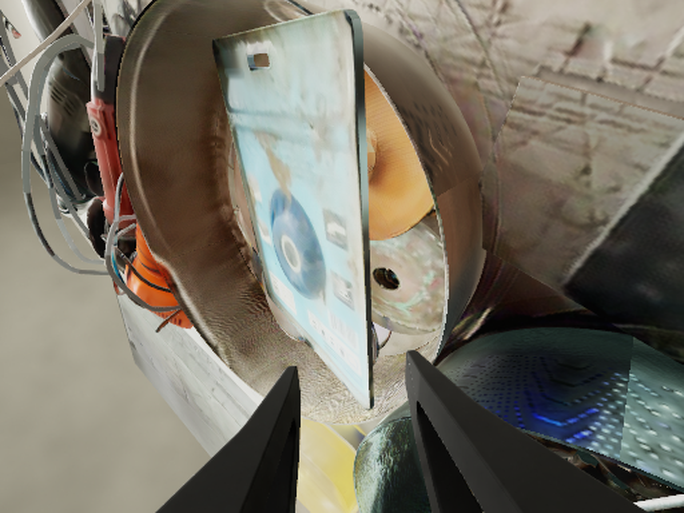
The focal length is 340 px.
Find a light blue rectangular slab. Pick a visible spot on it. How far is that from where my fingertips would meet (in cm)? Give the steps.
Where the fingertips would meet: pixel (352, 372), depth ≈ 11.0 cm
Light blue rectangular slab: pixel (321, 223), depth ≈ 17.8 cm
Ahead = object depth − fingertip depth = 17.8 − 11.0 = 6.8 cm
Right of the fingertips ≈ -1.4 cm
Down from the fingertips ≈ -5.4 cm
Total distance = √(ahead² + right² + down²) = √(6.8² + (-1.4)² + (-5.4)²) = 8.8 cm
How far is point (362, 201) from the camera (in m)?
0.137
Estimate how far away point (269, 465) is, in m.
0.068
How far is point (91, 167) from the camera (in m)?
0.461
